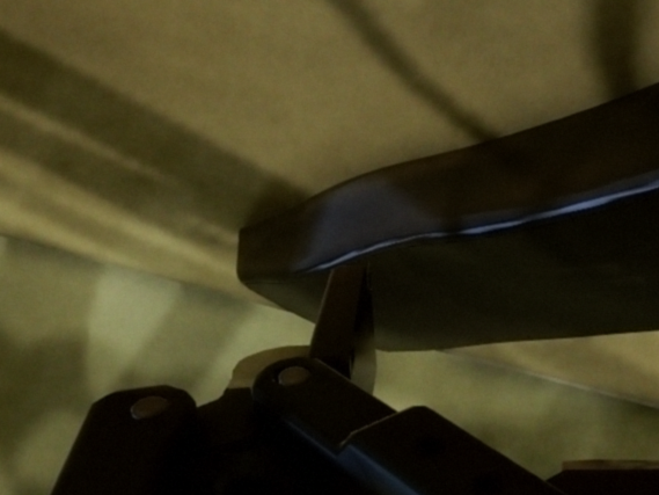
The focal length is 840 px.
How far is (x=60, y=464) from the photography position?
0.957ft

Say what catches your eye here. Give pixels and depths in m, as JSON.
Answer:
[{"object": "dark rectangular block", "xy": [646, 175], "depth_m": 0.109}]

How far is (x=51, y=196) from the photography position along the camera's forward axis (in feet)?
0.855

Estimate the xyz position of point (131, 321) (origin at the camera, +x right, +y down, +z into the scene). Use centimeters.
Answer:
(-6.9, 2.7, 30.8)

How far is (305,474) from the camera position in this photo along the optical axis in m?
0.116

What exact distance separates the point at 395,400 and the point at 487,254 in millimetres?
151

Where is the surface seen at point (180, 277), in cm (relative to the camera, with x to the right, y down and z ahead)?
(-5.1, 1.1, 30.3)

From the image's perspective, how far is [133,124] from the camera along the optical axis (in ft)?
0.635

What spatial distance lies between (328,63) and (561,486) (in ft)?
0.269

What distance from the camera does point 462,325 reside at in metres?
0.190

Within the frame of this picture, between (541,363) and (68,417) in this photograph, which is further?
(68,417)

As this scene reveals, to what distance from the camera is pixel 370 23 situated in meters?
0.130

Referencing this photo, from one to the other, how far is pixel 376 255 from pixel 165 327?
15.8 centimetres

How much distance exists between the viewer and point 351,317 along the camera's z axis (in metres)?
0.134

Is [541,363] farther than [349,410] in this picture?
Yes

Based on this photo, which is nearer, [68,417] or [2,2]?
[2,2]

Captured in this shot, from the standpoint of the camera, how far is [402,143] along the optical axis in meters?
0.161

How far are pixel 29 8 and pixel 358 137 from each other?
61 millimetres
